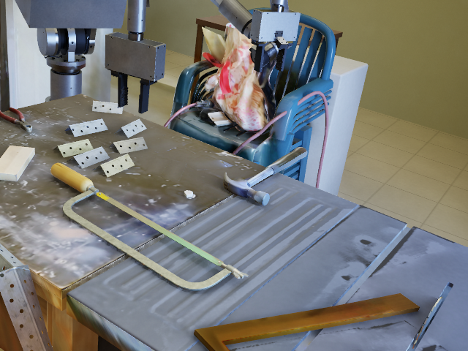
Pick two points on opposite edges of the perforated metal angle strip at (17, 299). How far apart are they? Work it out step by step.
True size ≈ 4.8 cm
Opposite edges: (5, 303), (36, 294)
Size in pixels = sqrt((36 - 5)^2 + (303 - 294)^2) = 32 px
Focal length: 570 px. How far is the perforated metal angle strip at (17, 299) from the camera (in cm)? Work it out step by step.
Distance = focal length * true size / size in pixels = 570 * 4.8 / 32 = 85.5 cm
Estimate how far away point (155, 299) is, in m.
0.858
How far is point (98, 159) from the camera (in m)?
1.255
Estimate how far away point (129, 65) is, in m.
1.349
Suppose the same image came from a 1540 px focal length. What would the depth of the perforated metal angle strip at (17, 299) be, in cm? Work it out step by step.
Distance = focal length * true size / size in pixels = 1540 * 4.8 / 32 = 231.0 cm
